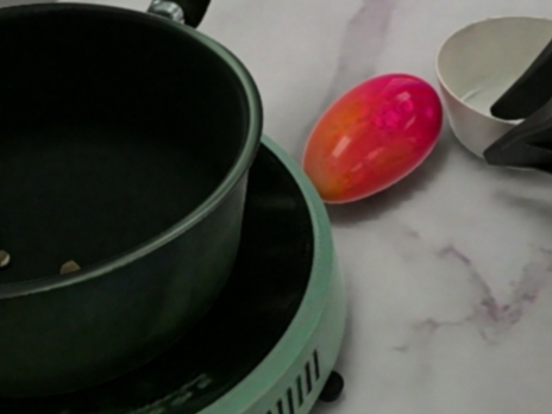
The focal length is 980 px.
What depth does the camera see the black saucepan @ <38, 107> at in mm?
The depth of the black saucepan @ <38, 107> is 538 mm.
distance from the spot at <196, 308> to the black saucepan @ <38, 107> in mm?
Taking depth into account, the spot at <196, 308> and the black saucepan @ <38, 107> are 172 mm apart.
Could you tell me how far apart the spot at <493, 345> and the spot at <115, 320> really are in mm?
The real-world distance between the spot at <493, 345> and the spot at <115, 320> is approximately 225 mm.
For the spot at <115, 320> and the spot at <493, 345>, which is farther from the camera?
Given the spot at <115, 320> and the spot at <493, 345>, the farther one from the lens is the spot at <493, 345>.
Could you estimate how far the spot at <466, 82> is from the camera in mm?
Along the camera's viewing axis, the spot at <466, 82> is 673 mm out.
